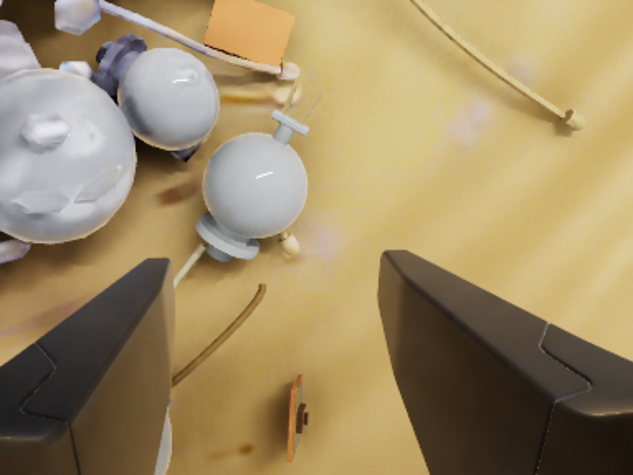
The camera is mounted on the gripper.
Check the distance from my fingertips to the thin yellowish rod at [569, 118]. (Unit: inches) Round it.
Looks like 4 in.
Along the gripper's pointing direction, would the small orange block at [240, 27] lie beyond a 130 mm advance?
no
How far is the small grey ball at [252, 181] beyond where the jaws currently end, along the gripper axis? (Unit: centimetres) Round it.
Estimated 3 cm.
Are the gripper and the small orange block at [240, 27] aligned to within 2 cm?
no
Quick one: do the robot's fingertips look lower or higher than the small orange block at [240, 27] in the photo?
In the photo, the robot's fingertips appear lower than the small orange block at [240, 27].
